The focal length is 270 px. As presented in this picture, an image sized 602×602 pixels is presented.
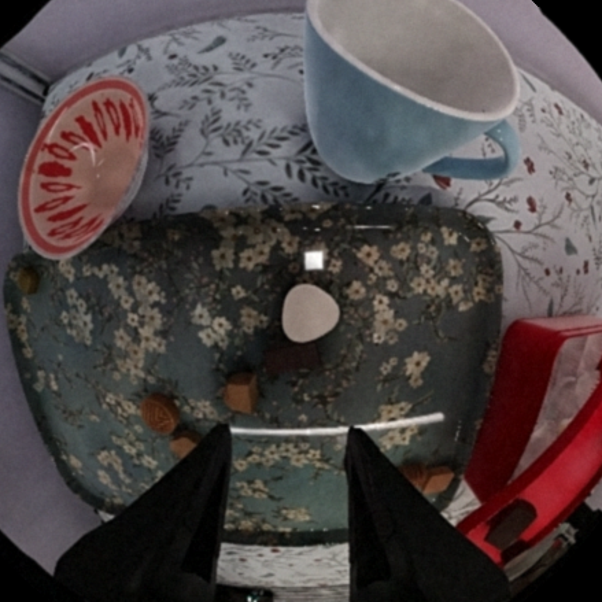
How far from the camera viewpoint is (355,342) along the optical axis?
17.0cm

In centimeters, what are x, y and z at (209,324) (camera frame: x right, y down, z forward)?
(-6.0, 1.5, 16.6)

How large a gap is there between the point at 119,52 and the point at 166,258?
23.8cm

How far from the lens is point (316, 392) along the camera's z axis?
17.4 cm

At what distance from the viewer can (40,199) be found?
0.112 m

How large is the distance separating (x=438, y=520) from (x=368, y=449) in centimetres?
3.6

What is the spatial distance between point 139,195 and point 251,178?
0.284 feet

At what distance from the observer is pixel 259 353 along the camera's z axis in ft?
0.555

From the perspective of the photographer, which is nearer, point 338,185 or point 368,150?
point 368,150

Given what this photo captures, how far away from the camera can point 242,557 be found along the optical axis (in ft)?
0.713

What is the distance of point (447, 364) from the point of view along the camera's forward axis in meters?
0.176

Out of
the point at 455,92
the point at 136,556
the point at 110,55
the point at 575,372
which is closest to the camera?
the point at 136,556

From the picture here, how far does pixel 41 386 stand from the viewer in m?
0.174

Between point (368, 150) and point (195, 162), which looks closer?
point (368, 150)

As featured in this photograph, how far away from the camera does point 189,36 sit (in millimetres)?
137

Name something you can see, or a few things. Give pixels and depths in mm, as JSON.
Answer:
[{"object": "blue mug", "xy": [373, 124], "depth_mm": 73}, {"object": "white chocolate", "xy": [305, 309], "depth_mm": 151}, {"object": "dark chocolate block", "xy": [299, 353], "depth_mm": 151}, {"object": "light brown square chocolate", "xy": [242, 391], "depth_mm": 153}]

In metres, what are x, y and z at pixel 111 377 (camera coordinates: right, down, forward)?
(-0.153, 0.064, 0.171)
